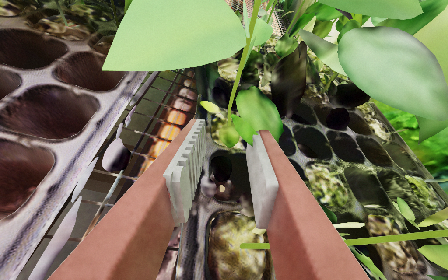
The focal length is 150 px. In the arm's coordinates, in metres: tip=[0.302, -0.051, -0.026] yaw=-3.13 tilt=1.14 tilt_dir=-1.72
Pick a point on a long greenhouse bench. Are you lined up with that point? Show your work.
Long greenhouse bench: at (161, 149)
Going straight down, the gripper lands at: (207, 169)
Gap right in the image ≈ -0.040 m
Gap up in the image ≈ 0.028 m
Image right, in the arm's axes = (cos(yaw), sin(yaw)) = (cos(-3.13), sin(-3.13)) = (-1.000, -0.012)
Image up, in the arm's axes = (-sin(yaw), cos(yaw)) = (0.012, -1.000)
Move = gap right * image right + gap up * image up = -0.040 * (-1.000, -0.012) + 0.028 * (0.012, -1.000) = (0.040, -0.028) m
Target = tip + move = (0.302, -0.051) + (0.040, -0.028) = (0.342, -0.079) m
Distance to move = sqrt(0.040^2 + (-0.028)^2) = 0.049 m
Lined up (within 0.02 m)? 0.049 >= 0.02, so no
